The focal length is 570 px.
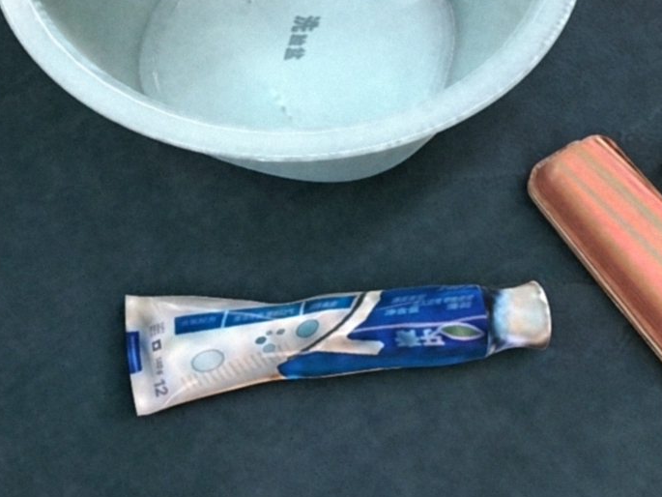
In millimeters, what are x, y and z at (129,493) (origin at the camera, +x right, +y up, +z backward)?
(-87, -106, -248)

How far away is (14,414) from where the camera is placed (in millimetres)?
259

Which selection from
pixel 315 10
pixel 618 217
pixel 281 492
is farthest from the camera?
pixel 315 10

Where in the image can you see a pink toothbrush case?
[594, 213]

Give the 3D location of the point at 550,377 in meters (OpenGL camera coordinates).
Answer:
(0.105, -0.062, -0.269)

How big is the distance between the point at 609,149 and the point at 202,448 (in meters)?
0.242

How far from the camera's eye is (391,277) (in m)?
0.286

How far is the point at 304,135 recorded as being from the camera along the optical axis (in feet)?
0.677

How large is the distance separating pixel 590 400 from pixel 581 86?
179mm

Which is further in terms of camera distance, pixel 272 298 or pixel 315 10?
pixel 315 10

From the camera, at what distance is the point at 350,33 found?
1.091ft

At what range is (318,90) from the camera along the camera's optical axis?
31.8 centimetres

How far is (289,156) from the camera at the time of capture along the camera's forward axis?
20.3 centimetres

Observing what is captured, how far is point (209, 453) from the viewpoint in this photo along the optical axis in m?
0.255

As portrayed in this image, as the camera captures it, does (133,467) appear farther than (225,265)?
No

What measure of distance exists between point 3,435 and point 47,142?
149 millimetres

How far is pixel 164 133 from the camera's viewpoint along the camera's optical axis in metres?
0.206

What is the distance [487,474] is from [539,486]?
24mm
